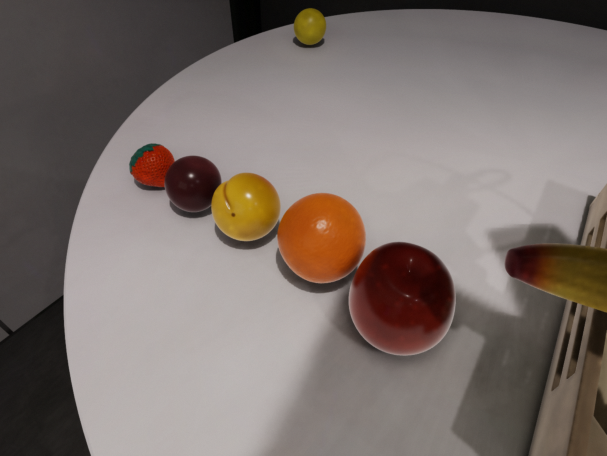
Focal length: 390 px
Report the depth value at the yellow banana at (x=566, y=273).
206 millimetres
How far back from the lens is the yellow lemon at (x=307, y=24)?
620 millimetres
How far off is the orange fruit at (x=325, y=254) from whoever took this picture?
286 millimetres
